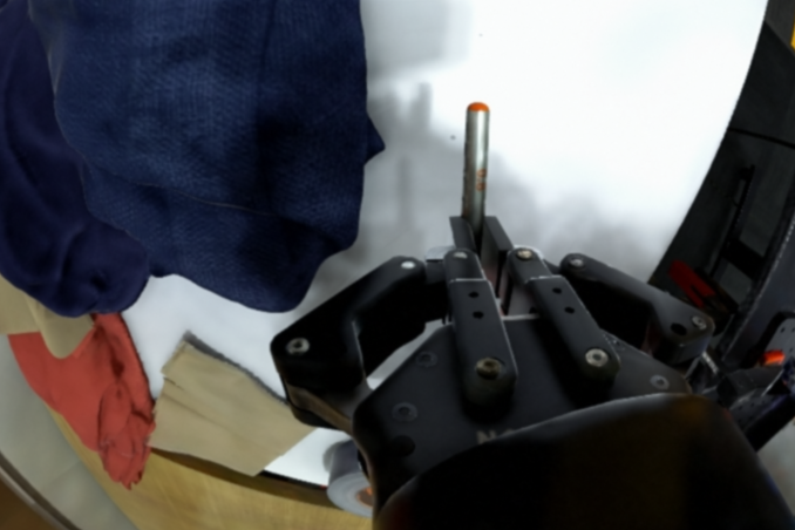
relative position of the creased brown sheet located at column 244, row 423 wrt fingertips in gripper coords
Answer in inches. Format: JSON Positive means right and down and forward.
Answer: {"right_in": -8.9, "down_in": 10.5, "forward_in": 3.1}
